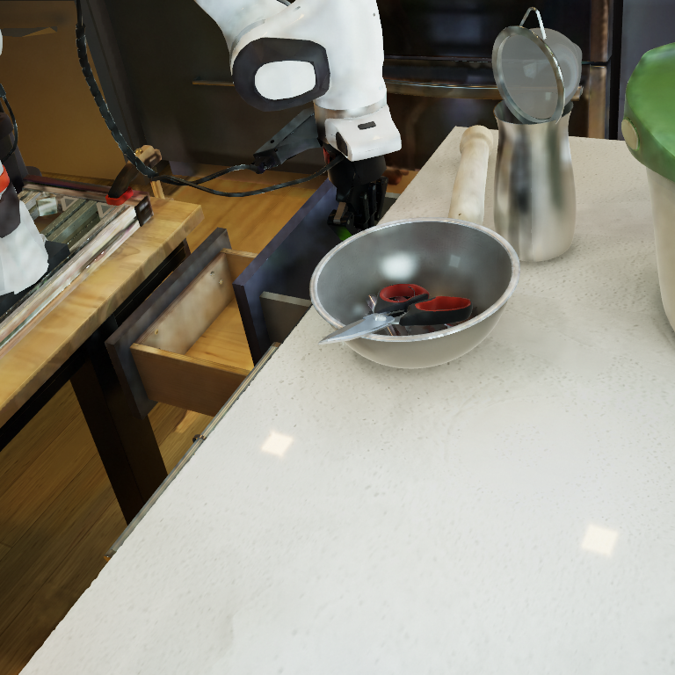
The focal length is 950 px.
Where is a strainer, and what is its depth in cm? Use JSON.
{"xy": [527, 82], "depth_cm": 96.4}
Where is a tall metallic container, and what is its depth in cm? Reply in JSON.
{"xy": [526, 211], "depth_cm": 96.6}
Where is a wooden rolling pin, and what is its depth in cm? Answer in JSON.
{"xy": [471, 205], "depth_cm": 104.4}
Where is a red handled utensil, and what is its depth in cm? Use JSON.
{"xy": [422, 305], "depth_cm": 91.5}
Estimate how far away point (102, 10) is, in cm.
291.7
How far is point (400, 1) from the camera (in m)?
2.330
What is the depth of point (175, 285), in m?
1.469
